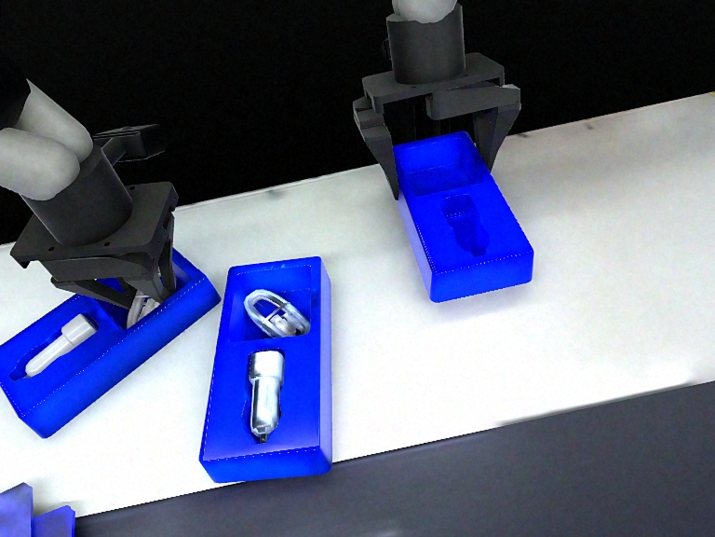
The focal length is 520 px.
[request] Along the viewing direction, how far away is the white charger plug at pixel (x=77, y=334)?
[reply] In camera coordinates, the white charger plug at pixel (x=77, y=334) has a depth of 396 millimeters.
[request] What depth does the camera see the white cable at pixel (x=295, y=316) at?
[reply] From where the picture was taken, the white cable at pixel (x=295, y=316) is about 406 millimeters away.
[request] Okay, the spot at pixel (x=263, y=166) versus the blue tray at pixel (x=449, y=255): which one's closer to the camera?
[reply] Weighing the spot at pixel (x=263, y=166) against the blue tray at pixel (x=449, y=255) for camera distance, the nearer is the blue tray at pixel (x=449, y=255).
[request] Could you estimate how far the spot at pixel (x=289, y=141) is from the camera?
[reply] The spot at pixel (x=289, y=141) has a depth from the camera of 1829 millimeters.
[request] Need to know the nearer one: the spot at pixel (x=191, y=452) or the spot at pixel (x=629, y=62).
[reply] Out of the spot at pixel (x=191, y=452) and the spot at pixel (x=629, y=62), closest to the camera is the spot at pixel (x=191, y=452).
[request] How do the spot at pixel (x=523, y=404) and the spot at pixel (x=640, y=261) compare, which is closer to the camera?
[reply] Looking at the spot at pixel (x=523, y=404) and the spot at pixel (x=640, y=261), the camera sits closer to the spot at pixel (x=523, y=404).
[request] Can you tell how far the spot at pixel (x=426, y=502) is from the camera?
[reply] From the lens, the spot at pixel (x=426, y=502) is about 318 millimeters away.
